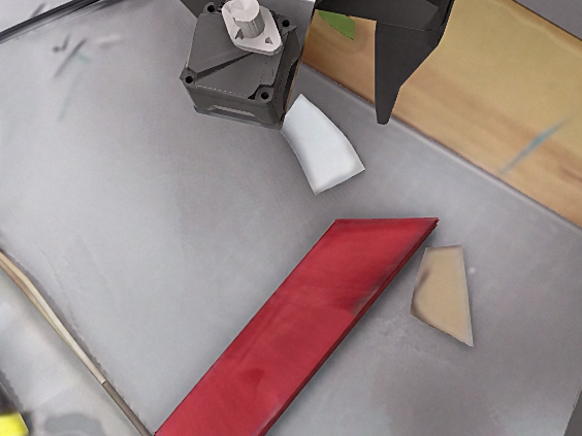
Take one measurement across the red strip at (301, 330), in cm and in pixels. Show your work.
Physical size ~ 3.3 cm
Edge pixels: (266, 301), (327, 352)
Size in pixels = sqrt((327 - 266)**2 + (352 - 301)**2) = 80 px
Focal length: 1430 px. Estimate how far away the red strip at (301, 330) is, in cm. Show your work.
Depth = focal length * physical size / size in pixels = 1430 * 3.3 / 80 = 59.0 cm
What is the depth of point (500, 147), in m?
0.627
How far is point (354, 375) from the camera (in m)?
0.590
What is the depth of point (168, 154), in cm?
63.9
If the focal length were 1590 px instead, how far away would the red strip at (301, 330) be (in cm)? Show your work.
Depth = focal length * physical size / size in pixels = 1590 * 3.3 / 80 = 65.6 cm
